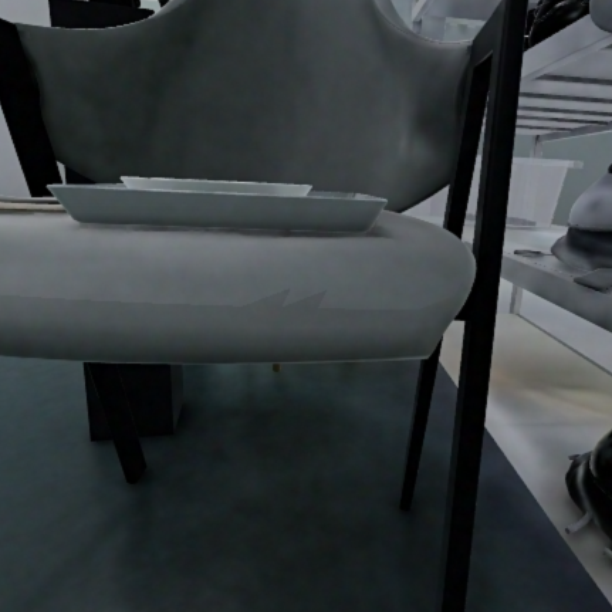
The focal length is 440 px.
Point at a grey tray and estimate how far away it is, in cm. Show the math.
Position in the image: (365, 215)
Edge pixels: (59, 202), (380, 213)
Size in pixels = √((380 - 59)² + (213 - 202)²) = 321 px
True size ≈ 19.4 cm
Depth = focal length × true size / size in pixels = 440 × 19.4 / 321 = 26.6 cm
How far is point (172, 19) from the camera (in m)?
0.584
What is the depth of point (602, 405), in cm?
123.2
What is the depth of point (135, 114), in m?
0.570
